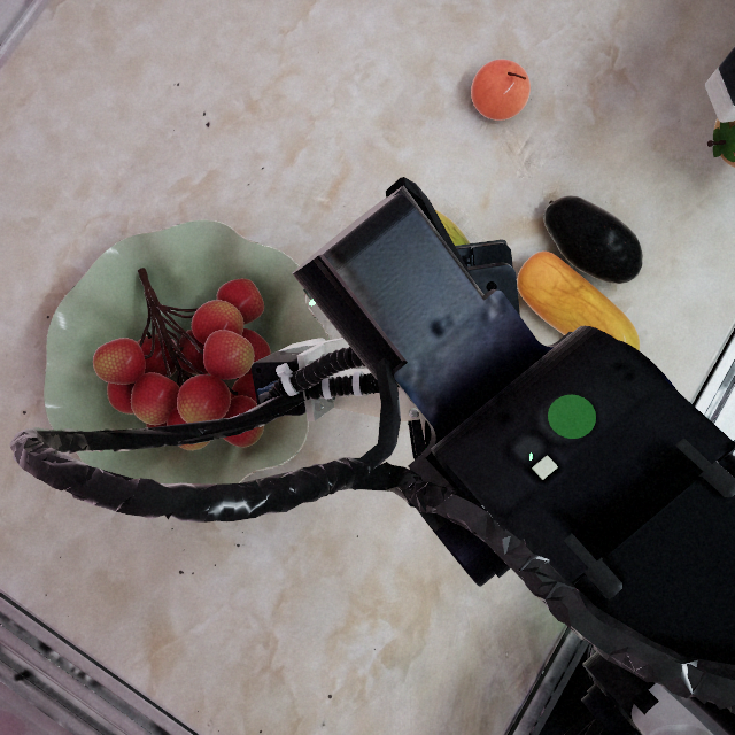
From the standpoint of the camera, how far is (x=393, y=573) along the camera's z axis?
59.9 centimetres

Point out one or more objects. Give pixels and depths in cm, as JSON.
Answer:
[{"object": "dark avocado", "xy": [583, 238], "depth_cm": 59.3}, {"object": "orange fruit", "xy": [502, 94], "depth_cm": 62.7}]

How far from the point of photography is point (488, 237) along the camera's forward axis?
0.644 meters

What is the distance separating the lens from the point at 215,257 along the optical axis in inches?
24.50

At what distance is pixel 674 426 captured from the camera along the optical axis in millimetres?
215

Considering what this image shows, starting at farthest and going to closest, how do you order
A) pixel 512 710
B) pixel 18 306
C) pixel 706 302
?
pixel 18 306 > pixel 706 302 > pixel 512 710

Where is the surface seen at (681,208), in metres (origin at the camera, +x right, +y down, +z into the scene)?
(0.270, -0.137, 0.636)

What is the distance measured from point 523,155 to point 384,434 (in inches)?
18.65

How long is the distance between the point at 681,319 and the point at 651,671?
0.485 metres

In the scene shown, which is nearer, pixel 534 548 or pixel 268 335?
pixel 534 548

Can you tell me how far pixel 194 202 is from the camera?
671 millimetres

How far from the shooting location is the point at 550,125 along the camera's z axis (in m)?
0.658

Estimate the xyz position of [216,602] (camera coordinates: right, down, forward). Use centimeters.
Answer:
(-12.4, 19.3, 60.6)

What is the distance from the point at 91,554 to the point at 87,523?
26mm

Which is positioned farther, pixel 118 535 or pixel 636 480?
pixel 118 535

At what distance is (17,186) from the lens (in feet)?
2.256

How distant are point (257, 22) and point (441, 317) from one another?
0.546 m

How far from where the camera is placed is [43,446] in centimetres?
22.0
